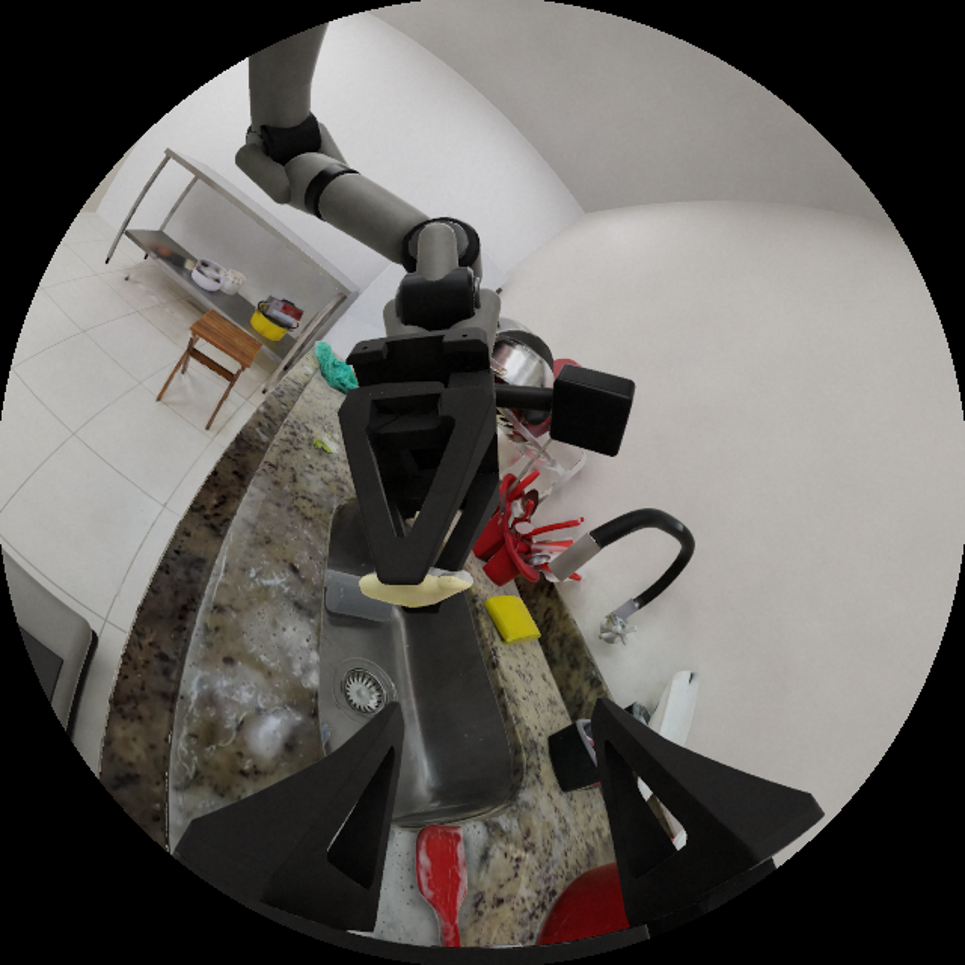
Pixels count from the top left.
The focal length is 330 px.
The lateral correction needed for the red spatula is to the left.
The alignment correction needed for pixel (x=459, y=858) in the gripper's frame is 2.4cm left and 23.7cm down.
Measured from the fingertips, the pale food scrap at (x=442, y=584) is 4.8cm away.
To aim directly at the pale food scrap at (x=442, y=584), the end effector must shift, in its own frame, up.
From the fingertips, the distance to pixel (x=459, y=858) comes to 23.9cm.
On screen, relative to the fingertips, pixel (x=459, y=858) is lower.
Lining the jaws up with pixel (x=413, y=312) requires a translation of 5.0cm left and 16.3cm up.
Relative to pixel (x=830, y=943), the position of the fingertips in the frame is higher.
